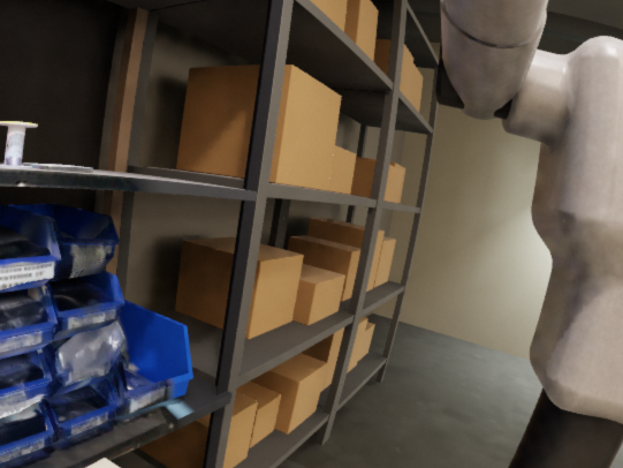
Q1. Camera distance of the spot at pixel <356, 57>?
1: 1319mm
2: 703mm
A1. 1

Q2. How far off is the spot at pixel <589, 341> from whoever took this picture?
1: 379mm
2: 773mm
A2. 1

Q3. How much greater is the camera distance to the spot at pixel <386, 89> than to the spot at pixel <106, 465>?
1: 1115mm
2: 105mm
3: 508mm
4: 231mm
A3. 1

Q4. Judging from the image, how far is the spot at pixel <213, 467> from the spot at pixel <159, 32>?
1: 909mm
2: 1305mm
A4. 2

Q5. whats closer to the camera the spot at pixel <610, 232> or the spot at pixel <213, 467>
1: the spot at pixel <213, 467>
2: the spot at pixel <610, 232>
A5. 2

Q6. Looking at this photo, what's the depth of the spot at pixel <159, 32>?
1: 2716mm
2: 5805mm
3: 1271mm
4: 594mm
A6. 3

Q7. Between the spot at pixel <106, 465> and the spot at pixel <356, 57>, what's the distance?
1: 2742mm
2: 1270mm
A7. 2

